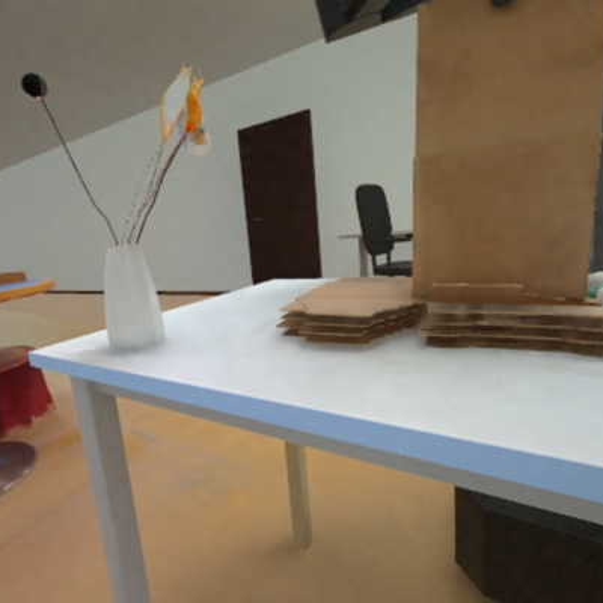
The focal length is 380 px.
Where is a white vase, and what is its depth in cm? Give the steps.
Position in the image: (145, 326)
Edges: (123, 244), (138, 349)
Size in the image = √((138 − 123)² + (349 − 244)²) = 106 px
Physical size ≈ 12.1 cm
Distance = focal length × physical size / size in the image = 380 × 12.1 / 106 = 43.4 cm
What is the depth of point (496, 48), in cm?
36.6
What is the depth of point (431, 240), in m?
0.417
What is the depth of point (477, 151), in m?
0.382
